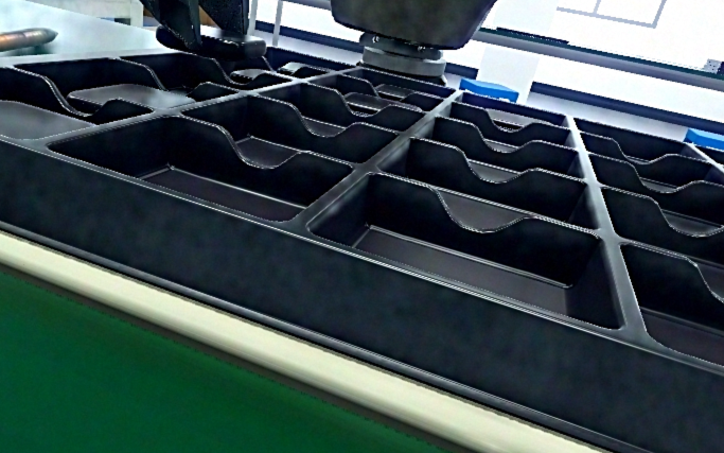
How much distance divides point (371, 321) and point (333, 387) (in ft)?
0.056

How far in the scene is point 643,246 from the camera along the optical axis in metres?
0.162

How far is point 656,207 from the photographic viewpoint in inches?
8.45

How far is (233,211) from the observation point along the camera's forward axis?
0.407 ft

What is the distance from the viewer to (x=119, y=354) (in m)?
0.107

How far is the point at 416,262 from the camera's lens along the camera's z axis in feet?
0.531

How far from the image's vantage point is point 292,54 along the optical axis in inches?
16.49

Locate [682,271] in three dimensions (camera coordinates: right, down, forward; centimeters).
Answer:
(8.7, 1.3, 16.0)

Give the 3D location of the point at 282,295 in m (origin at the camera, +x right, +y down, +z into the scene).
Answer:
(-0.018, 0.015, 0.122)

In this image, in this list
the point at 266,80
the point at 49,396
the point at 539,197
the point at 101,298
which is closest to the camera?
the point at 49,396

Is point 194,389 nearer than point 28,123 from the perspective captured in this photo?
Yes

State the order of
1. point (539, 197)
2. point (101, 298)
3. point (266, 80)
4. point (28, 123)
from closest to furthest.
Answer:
point (101, 298) → point (28, 123) → point (539, 197) → point (266, 80)

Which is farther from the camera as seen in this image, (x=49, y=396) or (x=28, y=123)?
(x=28, y=123)

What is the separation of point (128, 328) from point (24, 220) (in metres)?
0.047

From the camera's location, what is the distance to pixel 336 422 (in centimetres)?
10.3

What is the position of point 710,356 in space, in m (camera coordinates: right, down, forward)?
(0.087, 0.033, 0.147)

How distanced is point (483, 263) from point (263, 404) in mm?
90

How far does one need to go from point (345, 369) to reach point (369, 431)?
0.048 ft

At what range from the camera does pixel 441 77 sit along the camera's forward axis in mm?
573

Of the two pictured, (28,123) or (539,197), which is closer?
(28,123)

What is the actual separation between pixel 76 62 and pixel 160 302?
6.43 inches

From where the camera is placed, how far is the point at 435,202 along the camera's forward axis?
0.172 m

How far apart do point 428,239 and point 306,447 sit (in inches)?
3.60
